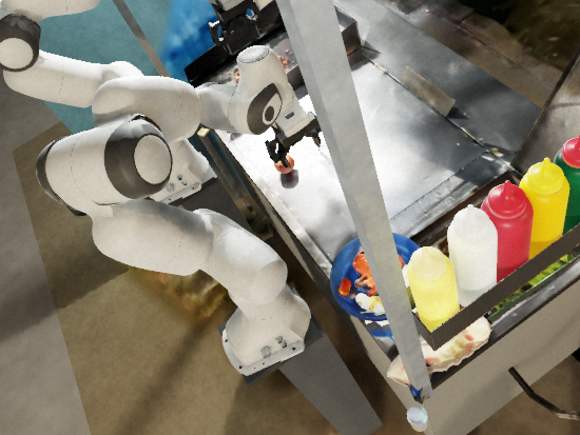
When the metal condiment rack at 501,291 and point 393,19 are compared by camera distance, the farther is point 393,19.
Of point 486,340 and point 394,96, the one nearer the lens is point 486,340.
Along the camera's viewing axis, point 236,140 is 1.71 m out.
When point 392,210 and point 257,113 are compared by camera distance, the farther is point 392,210.
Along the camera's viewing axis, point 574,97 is 1.19 m out.
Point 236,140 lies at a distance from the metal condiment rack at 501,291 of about 1.09 m.
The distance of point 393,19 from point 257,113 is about 1.00 m.
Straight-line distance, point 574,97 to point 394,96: 0.54 m.
